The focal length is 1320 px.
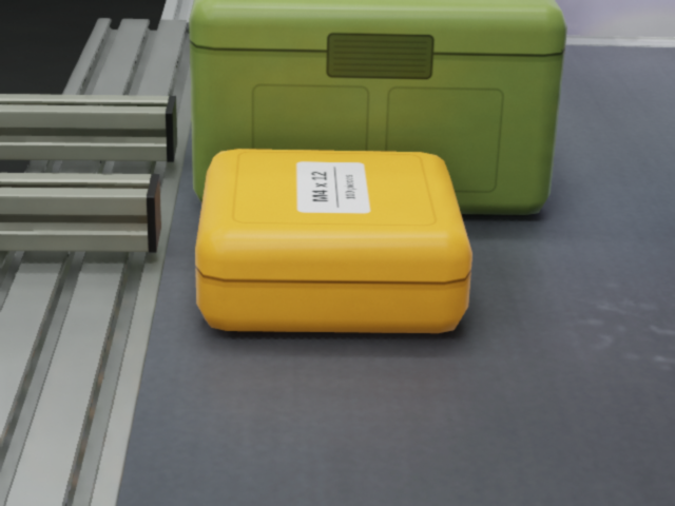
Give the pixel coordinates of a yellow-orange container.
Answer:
(386, 261)

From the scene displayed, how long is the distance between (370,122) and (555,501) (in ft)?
0.837

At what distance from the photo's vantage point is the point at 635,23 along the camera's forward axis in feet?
3.415

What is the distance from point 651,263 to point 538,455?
0.625ft

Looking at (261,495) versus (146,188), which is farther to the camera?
(146,188)

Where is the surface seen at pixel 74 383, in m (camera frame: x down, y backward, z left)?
(0.054, -0.544, 0.109)

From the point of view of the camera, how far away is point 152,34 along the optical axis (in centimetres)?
103.4

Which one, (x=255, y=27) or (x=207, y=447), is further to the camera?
(x=255, y=27)

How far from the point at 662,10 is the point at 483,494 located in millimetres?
657

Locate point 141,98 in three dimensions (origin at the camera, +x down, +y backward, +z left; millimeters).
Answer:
(-88, -752, 112)

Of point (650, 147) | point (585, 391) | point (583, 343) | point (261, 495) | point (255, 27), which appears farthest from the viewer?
point (650, 147)

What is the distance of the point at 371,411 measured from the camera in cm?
52.6

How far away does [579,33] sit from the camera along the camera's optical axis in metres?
1.044

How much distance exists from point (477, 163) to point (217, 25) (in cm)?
15.0

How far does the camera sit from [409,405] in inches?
20.91

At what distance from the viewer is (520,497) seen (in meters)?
0.477

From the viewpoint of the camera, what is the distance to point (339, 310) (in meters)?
0.567

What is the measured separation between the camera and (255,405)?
1.731 feet
